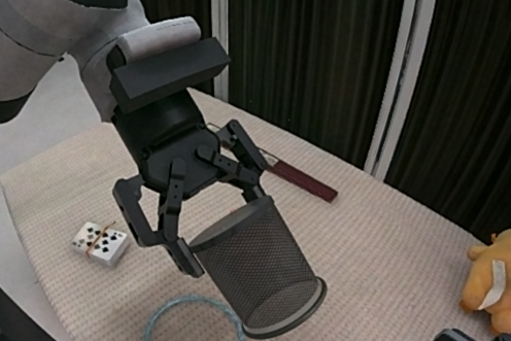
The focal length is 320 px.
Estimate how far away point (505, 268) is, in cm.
33.9
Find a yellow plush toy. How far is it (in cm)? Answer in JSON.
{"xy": [506, 272], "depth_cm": 33.3}
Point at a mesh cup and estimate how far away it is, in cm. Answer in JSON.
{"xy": [252, 238], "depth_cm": 24.1}
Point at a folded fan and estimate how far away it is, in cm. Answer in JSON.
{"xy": [315, 185], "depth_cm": 58.7}
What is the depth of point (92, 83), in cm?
24.5
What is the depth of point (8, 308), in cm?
46.1
